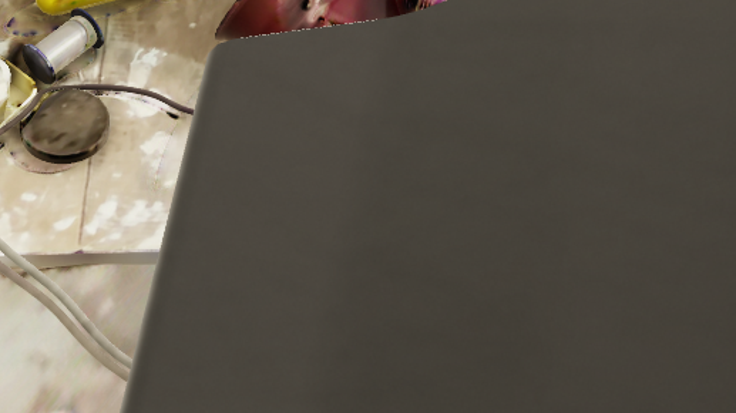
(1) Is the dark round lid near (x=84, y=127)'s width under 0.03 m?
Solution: no
